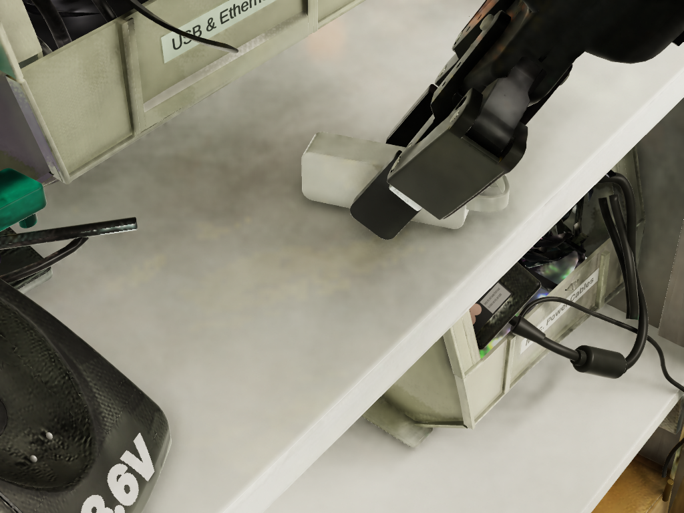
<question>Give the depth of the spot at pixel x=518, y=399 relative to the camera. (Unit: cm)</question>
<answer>89.2 centimetres</answer>
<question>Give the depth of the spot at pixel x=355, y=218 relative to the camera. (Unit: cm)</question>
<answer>51.9 centimetres</answer>
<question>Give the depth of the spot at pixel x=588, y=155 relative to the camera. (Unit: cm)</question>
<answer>57.3 centimetres</answer>
